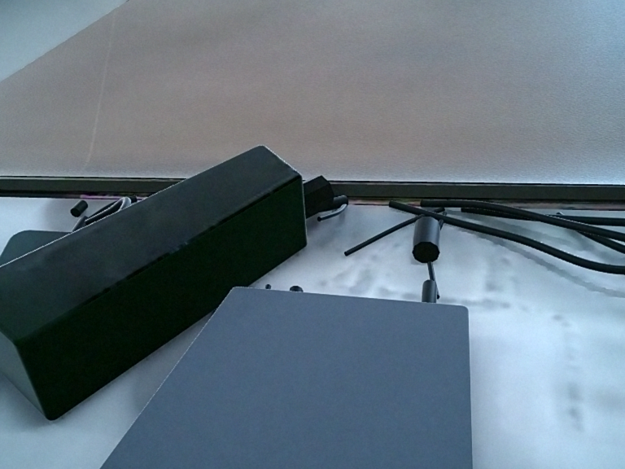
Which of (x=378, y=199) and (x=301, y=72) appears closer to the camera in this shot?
(x=378, y=199)

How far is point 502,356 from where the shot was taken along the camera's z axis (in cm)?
36.2

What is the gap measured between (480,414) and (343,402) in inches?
2.70

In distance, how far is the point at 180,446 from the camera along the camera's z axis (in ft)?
0.963

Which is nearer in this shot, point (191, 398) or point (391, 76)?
point (191, 398)

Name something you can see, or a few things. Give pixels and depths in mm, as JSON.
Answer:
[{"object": "big adapter", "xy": [155, 269], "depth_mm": 372}]

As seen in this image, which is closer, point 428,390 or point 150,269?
point 428,390

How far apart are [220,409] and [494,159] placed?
0.324m

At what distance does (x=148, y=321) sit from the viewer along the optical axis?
38.0 centimetres

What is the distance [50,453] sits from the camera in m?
0.339

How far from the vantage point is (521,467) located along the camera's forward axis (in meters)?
0.304

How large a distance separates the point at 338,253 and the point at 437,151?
16.0cm

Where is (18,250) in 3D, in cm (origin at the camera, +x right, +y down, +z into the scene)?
(-19.8, 1.1, 47.5)

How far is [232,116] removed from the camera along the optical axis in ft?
2.204

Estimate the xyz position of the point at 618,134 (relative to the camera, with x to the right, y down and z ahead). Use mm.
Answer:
(242, -79, 559)

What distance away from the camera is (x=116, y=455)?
0.290 meters

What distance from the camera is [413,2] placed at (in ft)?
3.082

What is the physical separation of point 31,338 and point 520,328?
24.8cm
